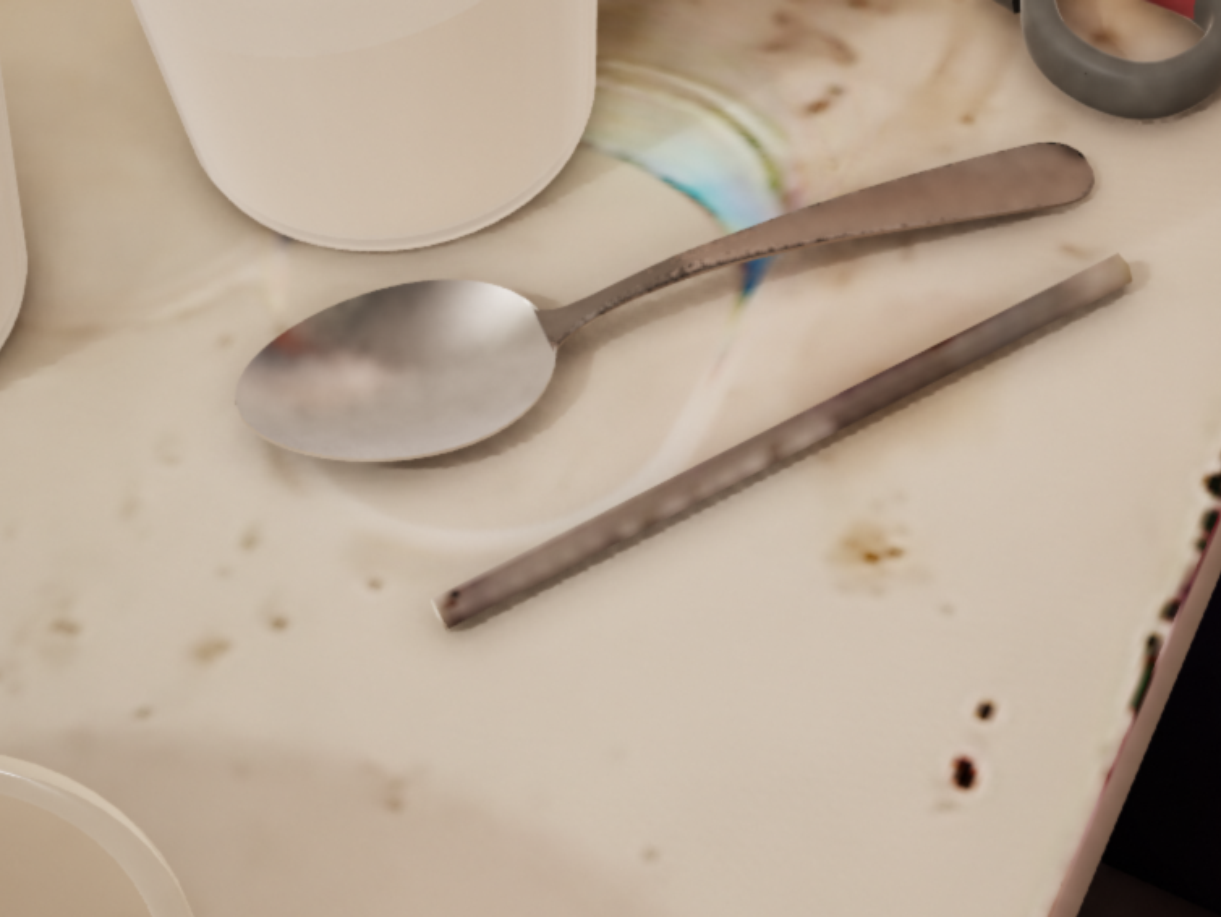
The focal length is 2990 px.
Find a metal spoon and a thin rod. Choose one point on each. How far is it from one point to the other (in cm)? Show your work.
Metal spoon: at (415, 336), depth ~ 56.8 cm
Thin rod: at (786, 444), depth ~ 54.9 cm
Difference across the image ~ 7.3 cm
Depth difference = 56.8 - 54.9 = 1.9 cm
Straight-line distance = sqrt(difference across the image**2 + depth difference**2) = sqrt(7.3**2 + 1.9**2) = 7.5 cm
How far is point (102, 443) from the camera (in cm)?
56.3
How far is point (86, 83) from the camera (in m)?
0.617
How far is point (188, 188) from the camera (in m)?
0.599
